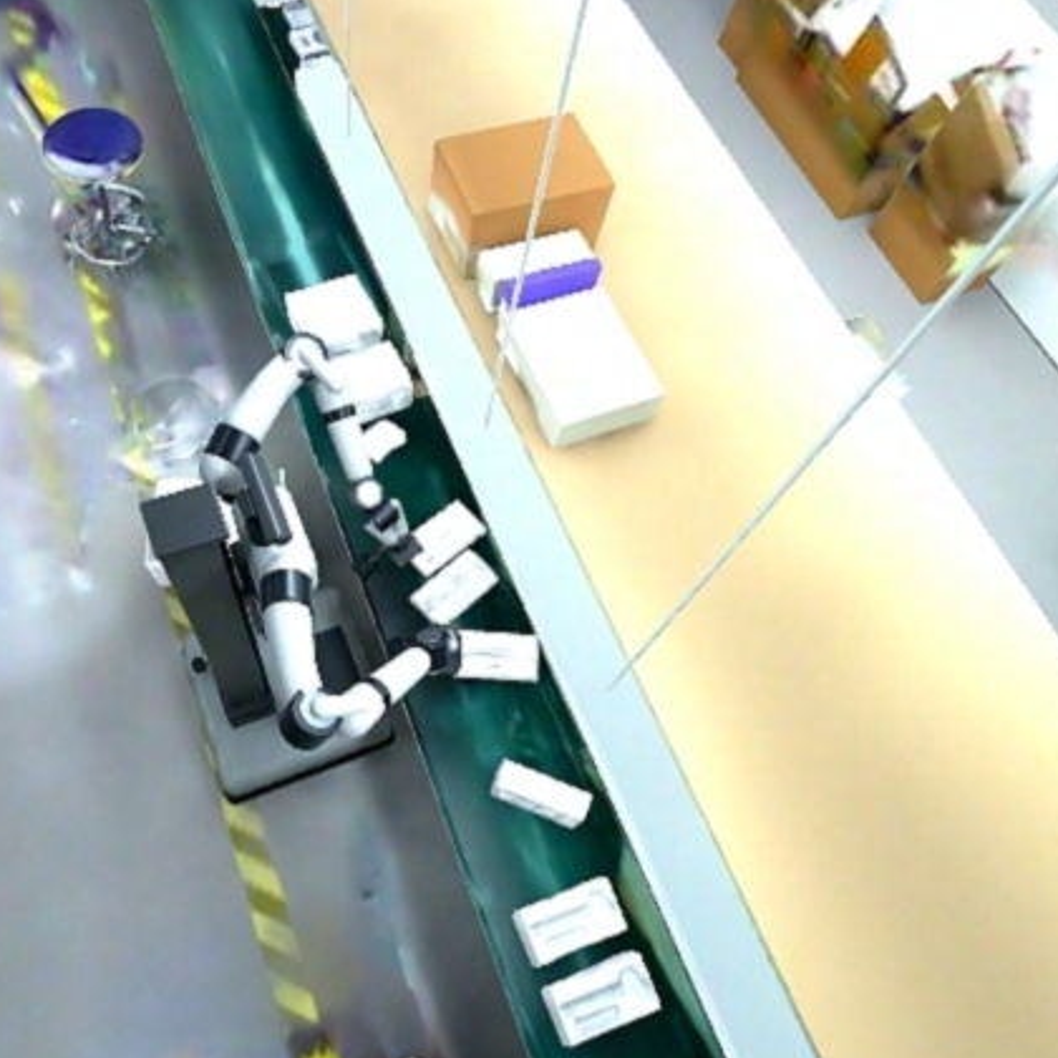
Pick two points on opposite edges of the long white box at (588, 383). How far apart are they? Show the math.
Actual size ≈ 27.0 cm
Edges: (546, 302), (613, 430)
Size in pixels = √((613 - 546)² + (430 - 302)²) = 144 px
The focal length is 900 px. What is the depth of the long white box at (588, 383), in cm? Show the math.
Depth = focal length · actual size / size in pixels = 900 · 27.0 / 144 = 168.8 cm
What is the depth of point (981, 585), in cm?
155.7
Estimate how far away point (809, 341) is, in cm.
175.7
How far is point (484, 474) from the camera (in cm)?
110.2
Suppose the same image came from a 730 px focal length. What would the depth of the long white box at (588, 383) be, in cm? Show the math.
Depth = focal length · actual size / size in pixels = 730 · 27.0 / 144 = 136.9 cm
